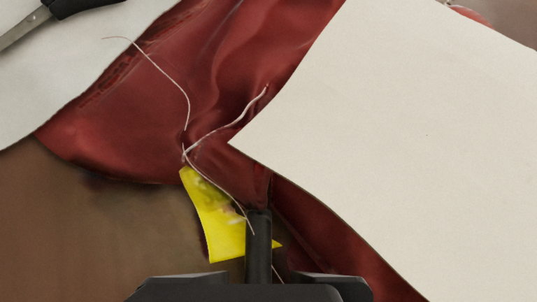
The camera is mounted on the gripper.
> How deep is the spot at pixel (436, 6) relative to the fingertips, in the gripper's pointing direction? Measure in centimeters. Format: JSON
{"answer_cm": 1.4}
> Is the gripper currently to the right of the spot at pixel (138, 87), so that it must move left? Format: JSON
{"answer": true}
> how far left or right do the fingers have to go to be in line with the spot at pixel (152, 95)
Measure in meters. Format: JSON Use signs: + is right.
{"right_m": -0.067}
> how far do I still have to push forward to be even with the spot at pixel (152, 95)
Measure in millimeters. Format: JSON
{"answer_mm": 6}
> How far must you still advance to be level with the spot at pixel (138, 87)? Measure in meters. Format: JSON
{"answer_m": 0.008}
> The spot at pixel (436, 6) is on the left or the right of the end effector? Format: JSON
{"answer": "right"}
